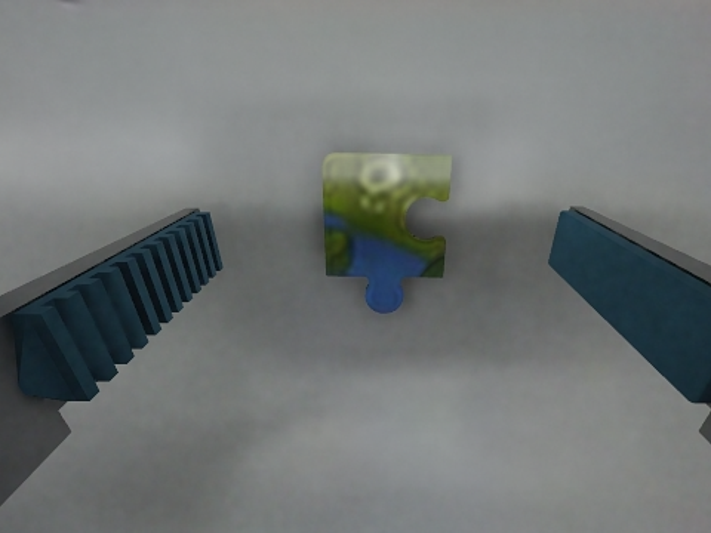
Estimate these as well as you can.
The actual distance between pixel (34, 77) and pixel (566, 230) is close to 162 mm.
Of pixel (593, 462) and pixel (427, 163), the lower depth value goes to pixel (427, 163).
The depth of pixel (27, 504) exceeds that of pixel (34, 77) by 56 mm.
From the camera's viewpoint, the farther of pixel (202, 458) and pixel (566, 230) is pixel (202, 458).
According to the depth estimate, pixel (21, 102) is 113 mm from the camera.
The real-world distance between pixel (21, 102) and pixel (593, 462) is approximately 253 mm.
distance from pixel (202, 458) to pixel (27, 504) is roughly 90 mm
